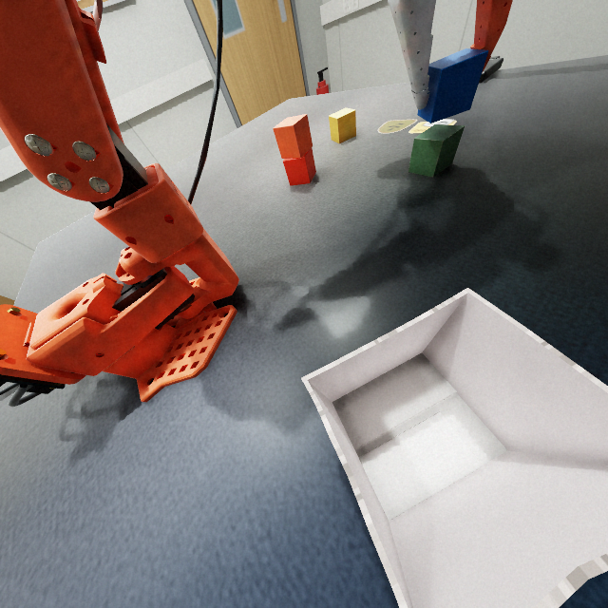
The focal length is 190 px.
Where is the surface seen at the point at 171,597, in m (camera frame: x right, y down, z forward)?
(-0.055, 0.121, 0.077)

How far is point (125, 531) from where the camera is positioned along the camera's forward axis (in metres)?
0.09

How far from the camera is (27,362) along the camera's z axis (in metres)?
0.10

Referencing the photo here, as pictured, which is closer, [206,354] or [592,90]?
[206,354]

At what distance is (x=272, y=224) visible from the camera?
213mm

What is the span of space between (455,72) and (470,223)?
10.6 centimetres

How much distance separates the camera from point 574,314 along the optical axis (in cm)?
9.5

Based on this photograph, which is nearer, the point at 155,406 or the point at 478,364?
the point at 478,364

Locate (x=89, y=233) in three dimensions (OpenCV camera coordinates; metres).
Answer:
(-0.417, -0.138, 0.364)

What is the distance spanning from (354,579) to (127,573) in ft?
0.34

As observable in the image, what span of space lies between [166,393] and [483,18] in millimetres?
330

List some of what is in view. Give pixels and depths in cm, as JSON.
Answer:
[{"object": "orange cube", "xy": [298, 139], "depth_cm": 20.9}, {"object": "yellow cube", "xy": [347, 124], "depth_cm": 27.6}, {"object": "red cube", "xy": [304, 175], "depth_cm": 23.7}, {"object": "green cube", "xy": [432, 142], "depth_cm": 16.8}, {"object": "blue cube", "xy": [455, 74], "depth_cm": 13.5}]

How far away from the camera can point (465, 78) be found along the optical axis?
13.6 cm

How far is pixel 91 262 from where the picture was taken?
0.28 meters

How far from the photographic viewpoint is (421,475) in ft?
0.25

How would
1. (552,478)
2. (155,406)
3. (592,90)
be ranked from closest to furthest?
(552,478) → (155,406) → (592,90)

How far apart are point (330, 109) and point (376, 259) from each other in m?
0.46

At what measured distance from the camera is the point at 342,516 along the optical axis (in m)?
0.08
